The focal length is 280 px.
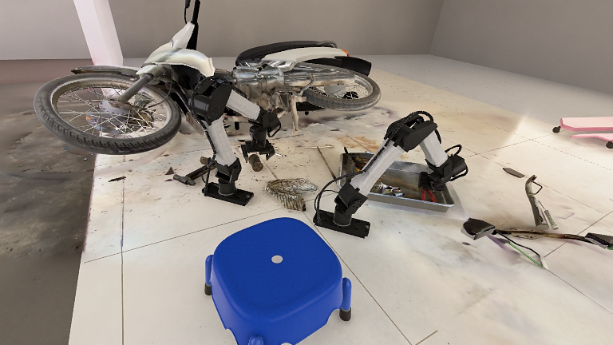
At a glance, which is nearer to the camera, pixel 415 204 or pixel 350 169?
pixel 415 204

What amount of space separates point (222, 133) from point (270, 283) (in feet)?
1.805

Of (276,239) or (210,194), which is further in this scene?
(210,194)

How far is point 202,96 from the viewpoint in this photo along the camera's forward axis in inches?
33.71

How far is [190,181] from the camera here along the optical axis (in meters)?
1.128

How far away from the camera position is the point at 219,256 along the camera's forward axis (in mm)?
628

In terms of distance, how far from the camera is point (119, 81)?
1.376 meters

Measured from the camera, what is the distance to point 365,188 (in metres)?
0.906

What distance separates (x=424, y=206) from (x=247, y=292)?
2.649 ft

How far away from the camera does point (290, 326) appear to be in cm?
54.0

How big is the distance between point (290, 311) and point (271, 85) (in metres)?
1.205

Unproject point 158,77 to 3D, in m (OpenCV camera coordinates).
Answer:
(-0.794, -0.507, 1.479)

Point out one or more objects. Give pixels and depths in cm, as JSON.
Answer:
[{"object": "striped cloth rag", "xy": [296, 201], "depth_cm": 108.9}, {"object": "metal footrest bracket", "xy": [607, 241], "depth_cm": 91.6}, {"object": "white motorcycle", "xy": [253, 75], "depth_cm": 141.0}, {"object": "long black bar", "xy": [189, 180], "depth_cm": 113.3}]

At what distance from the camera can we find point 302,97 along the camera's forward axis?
4.339ft

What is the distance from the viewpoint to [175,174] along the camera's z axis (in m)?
1.164

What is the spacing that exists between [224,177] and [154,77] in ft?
2.663

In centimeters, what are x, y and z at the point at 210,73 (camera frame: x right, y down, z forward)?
(-45.0, -46.5, 129.2)
